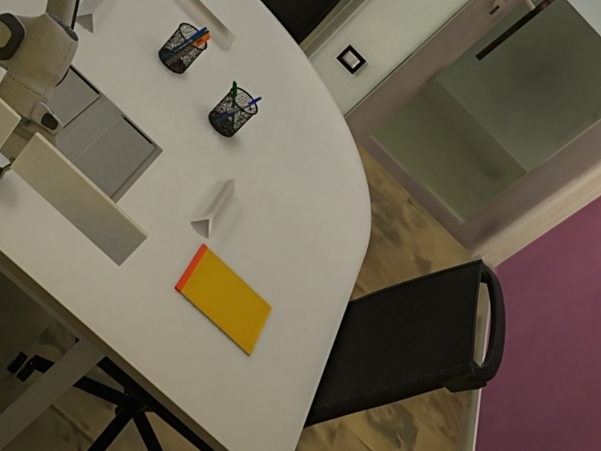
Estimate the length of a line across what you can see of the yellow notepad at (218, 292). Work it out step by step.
True size ~ 21.2 cm
Edge pixels: (188, 265), (261, 331)
Size in the image = sqrt((261 - 188)**2 + (331 - 265)**2) = 98 px
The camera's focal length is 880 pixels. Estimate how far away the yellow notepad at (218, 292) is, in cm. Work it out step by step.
Distance from the camera = focal length * true size / size in the image = 880 * 21.2 / 98 = 190.4 cm
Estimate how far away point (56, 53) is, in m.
1.534
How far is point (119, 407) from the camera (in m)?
2.395
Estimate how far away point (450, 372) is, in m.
1.729
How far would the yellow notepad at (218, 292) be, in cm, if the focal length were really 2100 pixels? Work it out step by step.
Distance from the camera = focal length * true size / size in the image = 2100 * 21.2 / 98 = 454.3 cm
